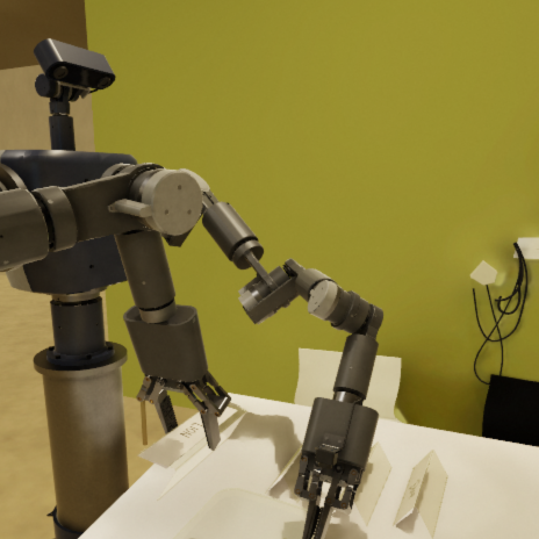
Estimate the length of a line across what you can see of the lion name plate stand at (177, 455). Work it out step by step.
True size ≈ 6.1 cm
Endpoints: (163, 435), (189, 472)
Size in the image = √((189 - 163)² + (472 - 435)²) = 45 px
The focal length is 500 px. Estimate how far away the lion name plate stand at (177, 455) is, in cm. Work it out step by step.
Depth = focal length · true size / size in the image = 500 · 6.1 / 45 = 67.8 cm
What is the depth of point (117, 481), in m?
1.06
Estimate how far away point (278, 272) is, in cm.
105.3
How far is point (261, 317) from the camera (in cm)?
103.9
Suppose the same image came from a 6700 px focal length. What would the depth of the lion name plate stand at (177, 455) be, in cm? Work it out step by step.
Depth = focal length · true size / size in the image = 6700 · 6.1 / 45 = 908.2 cm
